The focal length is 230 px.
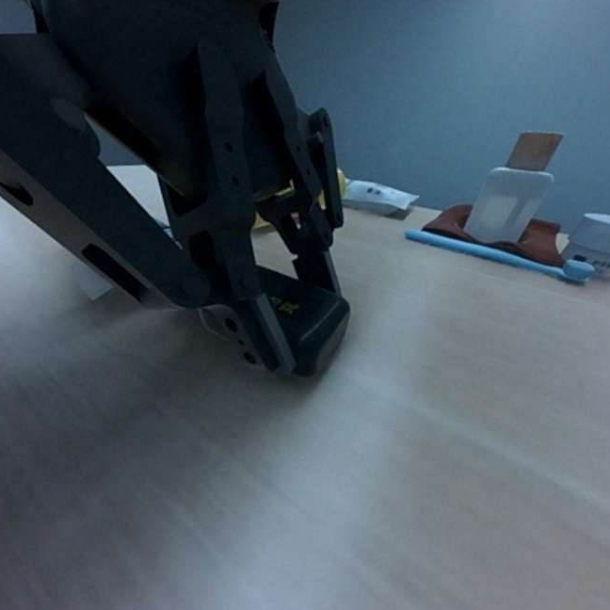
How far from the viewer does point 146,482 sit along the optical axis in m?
0.077

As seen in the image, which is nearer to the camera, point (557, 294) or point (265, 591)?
point (265, 591)

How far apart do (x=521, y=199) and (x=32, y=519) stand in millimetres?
398

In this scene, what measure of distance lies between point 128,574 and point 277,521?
0.128 feet

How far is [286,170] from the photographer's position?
10.1 cm

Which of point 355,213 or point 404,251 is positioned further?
point 355,213

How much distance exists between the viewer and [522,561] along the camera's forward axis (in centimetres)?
5.7

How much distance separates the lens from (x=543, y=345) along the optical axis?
0.131 m

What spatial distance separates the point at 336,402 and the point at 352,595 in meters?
0.056

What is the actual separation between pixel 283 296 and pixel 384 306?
81 millimetres

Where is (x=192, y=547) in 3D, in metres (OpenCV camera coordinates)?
(-0.031, 0.070, 0.063)

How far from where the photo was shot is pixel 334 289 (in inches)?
5.00

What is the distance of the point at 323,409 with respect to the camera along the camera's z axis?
0.319 ft

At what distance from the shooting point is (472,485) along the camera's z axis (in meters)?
0.072

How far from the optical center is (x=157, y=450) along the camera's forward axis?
3.34 inches

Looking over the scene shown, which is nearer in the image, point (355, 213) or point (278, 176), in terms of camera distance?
point (278, 176)

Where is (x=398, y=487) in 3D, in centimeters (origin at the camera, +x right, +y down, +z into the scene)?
(3.4, 6.5, 7.3)
